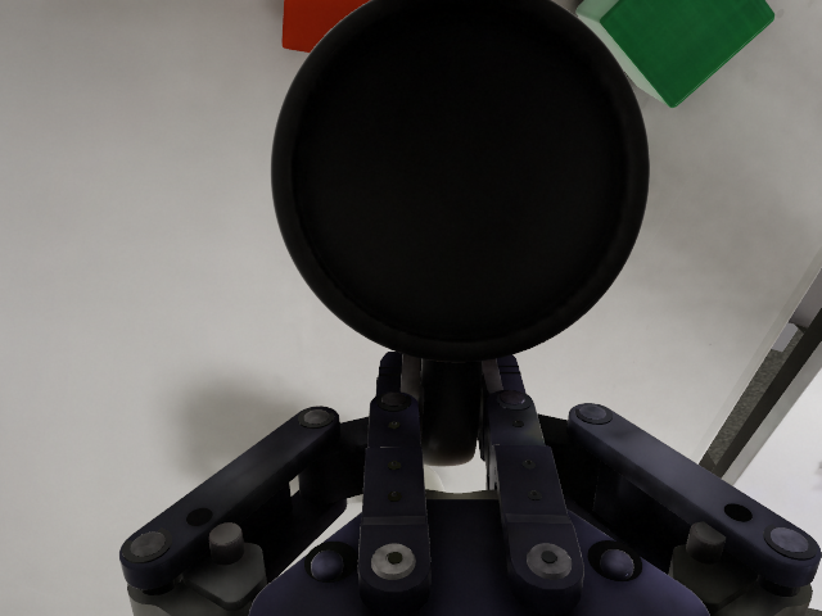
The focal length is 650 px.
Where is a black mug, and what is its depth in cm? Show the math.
Location: (397, 167)
Opposite edges: (355, 10), (565, 329)
Apparent size = sqrt((565 - 355)^2 + (329 - 10)^2) = 382 px
Physical size: about 8.5 cm
Distance = focal length * physical size / apparent size = 650 * 8.5 / 382 = 14.5 cm
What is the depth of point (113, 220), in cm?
35.2
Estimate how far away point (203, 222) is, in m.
0.352
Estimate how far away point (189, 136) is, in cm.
33.0
